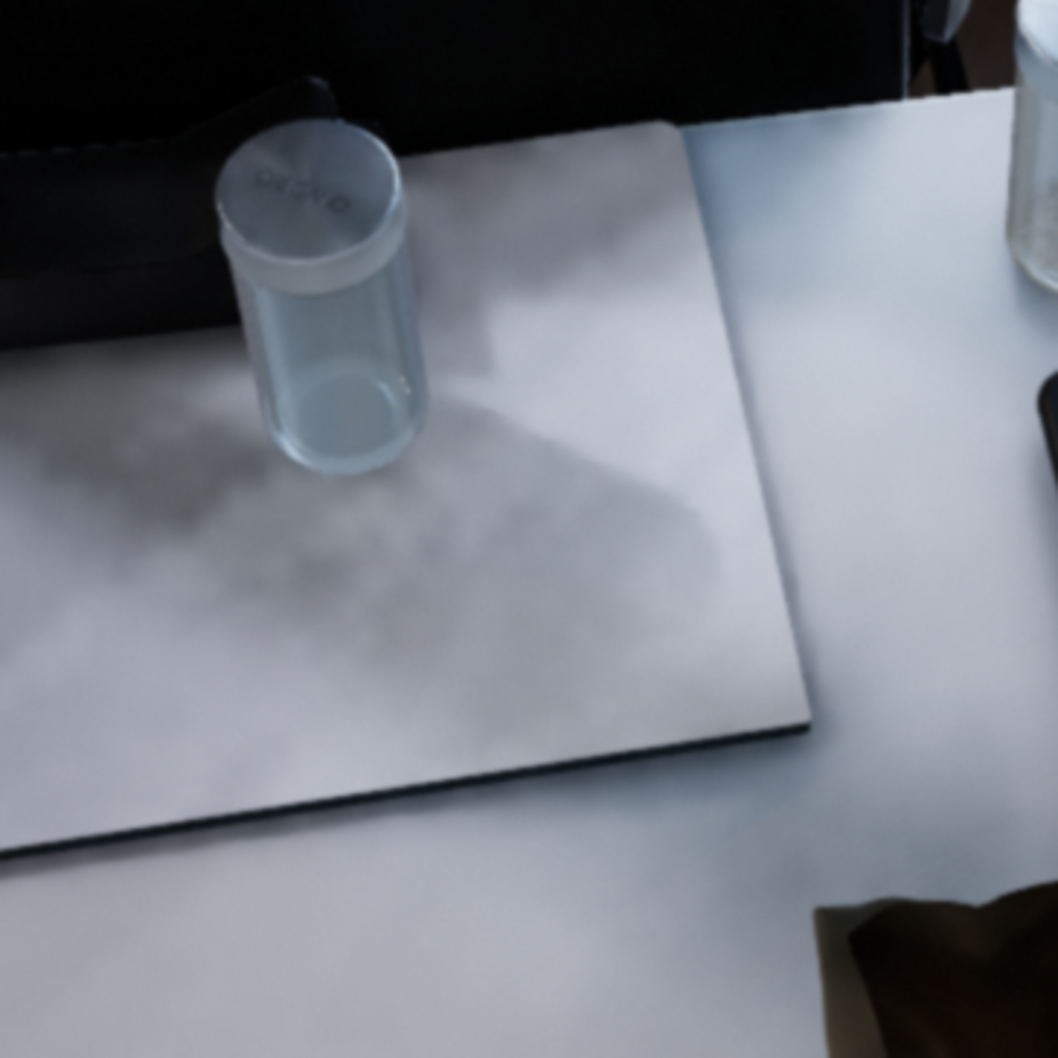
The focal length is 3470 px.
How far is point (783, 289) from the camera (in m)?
0.924
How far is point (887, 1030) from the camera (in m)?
0.693
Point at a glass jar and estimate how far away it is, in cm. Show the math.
Pixel: (329, 417)
Endpoints: (253, 374), (420, 348)
Size in the image = √((420 − 253)² + (374 − 348)²) = 169 px
Real size ≈ 4.2 cm
Depth = focal length × real size ÷ size in the image = 3470 × 4.2 ÷ 169 = 86.2 cm
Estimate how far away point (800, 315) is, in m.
0.918
